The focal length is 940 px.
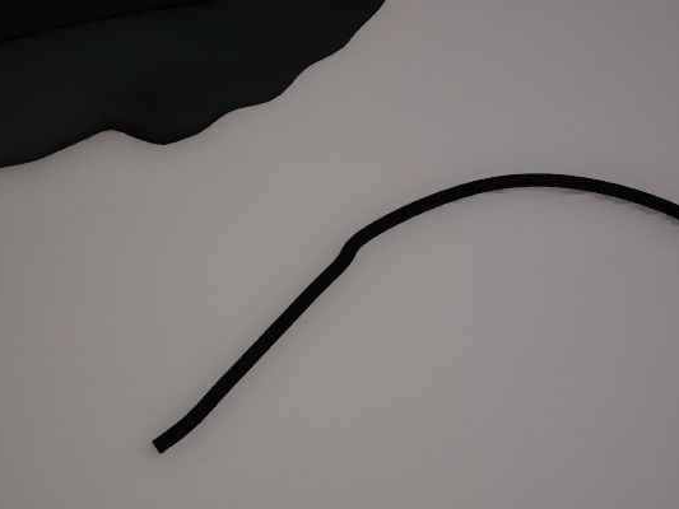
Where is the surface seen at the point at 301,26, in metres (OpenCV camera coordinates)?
(-0.009, -0.057, 0.232)

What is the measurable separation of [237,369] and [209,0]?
94mm

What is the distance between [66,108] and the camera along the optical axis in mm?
218

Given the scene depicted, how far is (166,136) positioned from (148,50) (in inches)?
0.86

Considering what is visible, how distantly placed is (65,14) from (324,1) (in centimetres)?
6.3

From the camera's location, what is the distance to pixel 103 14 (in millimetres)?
223

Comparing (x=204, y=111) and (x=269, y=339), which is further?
(x=204, y=111)

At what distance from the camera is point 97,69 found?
0.22m

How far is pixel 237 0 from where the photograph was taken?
9.20 inches

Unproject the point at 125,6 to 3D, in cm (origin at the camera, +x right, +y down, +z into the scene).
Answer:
(-5.1, -6.0, 22.5)

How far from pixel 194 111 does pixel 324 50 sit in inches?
1.41

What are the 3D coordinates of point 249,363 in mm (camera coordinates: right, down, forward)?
(-19, 23, 200)

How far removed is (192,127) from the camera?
0.22m

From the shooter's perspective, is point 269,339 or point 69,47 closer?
point 269,339

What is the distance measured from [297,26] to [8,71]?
7.0 centimetres

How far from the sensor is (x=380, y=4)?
235 millimetres

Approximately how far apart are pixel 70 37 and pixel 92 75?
12mm

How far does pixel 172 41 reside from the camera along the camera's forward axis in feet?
0.74

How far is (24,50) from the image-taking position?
22.1 cm

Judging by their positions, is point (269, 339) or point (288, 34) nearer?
point (269, 339)

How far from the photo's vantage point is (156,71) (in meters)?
0.22
